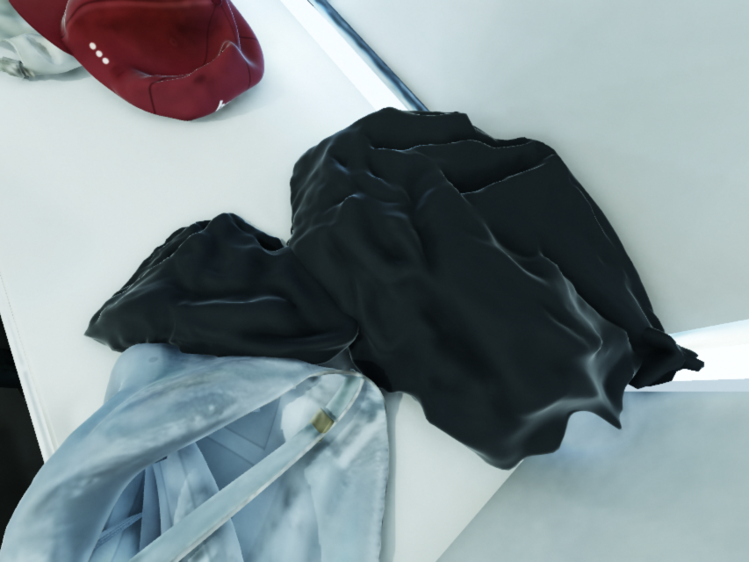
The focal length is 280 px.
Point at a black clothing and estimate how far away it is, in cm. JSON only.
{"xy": [514, 291], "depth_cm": 18.7}
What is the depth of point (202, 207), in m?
0.282
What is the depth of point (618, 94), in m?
0.195
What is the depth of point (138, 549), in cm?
15.5
